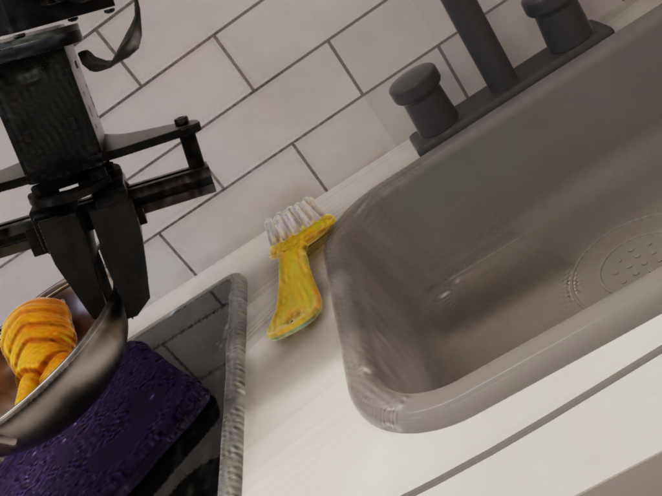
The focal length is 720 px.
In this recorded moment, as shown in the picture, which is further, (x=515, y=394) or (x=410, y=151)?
(x=410, y=151)

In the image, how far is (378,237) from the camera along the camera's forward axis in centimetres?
37.4

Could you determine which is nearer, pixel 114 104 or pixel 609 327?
pixel 609 327

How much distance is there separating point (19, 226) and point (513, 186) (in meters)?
0.236

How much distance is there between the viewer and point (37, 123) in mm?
250

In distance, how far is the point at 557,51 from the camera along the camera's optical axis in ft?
1.218

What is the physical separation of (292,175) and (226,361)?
13.5cm

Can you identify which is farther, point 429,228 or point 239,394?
point 429,228

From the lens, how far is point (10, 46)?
0.765 feet

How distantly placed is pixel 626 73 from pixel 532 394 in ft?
0.677

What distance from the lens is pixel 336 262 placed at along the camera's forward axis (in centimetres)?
33.7

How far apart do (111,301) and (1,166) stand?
183 mm

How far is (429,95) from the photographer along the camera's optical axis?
0.371 metres

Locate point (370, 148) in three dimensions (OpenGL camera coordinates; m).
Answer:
(0.023, 0.058, -0.420)

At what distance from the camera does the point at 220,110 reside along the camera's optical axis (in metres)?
0.402

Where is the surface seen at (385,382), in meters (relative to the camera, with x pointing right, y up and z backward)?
(0.020, -0.049, -0.261)

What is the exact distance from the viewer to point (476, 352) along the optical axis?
1.079 ft

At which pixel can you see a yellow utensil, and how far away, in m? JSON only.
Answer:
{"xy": [304, 232], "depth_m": 0.360}
